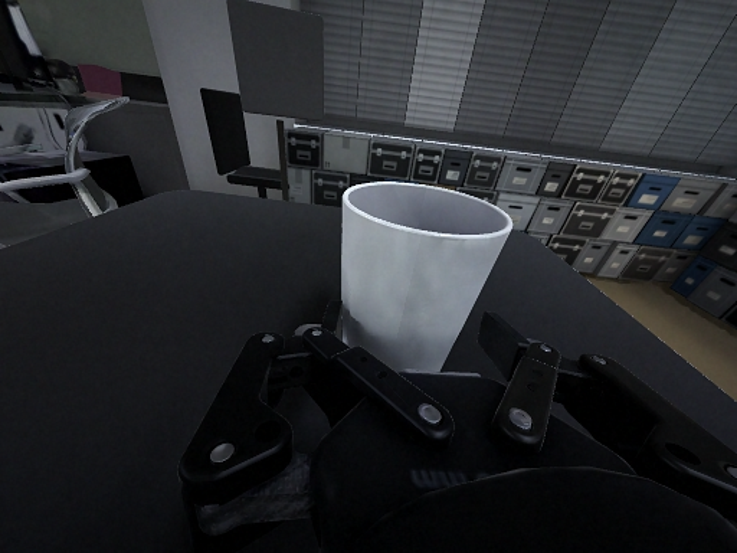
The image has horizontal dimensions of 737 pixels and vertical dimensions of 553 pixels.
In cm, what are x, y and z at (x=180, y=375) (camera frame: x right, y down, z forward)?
(-12.6, 6.6, 17.4)

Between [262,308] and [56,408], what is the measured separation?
0.424ft

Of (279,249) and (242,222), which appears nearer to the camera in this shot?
(279,249)

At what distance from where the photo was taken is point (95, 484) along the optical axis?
122mm

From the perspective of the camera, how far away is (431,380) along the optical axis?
0.295 ft

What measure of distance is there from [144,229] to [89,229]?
5.8cm

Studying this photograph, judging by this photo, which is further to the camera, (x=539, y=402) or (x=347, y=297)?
(x=347, y=297)

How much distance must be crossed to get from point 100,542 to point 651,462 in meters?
0.200

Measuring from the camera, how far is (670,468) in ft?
0.214

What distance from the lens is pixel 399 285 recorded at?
0.112 m

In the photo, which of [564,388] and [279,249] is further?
[279,249]

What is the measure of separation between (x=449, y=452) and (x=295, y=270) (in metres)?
0.262

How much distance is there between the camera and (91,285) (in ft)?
0.785

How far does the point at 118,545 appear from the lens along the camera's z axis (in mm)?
107

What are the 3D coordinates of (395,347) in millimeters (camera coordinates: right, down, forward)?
(14, 37, 134)

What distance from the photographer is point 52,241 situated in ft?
0.972

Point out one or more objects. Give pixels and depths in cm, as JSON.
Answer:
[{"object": "white mug", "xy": [403, 239], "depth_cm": 10.0}]

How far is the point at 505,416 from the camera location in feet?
0.227
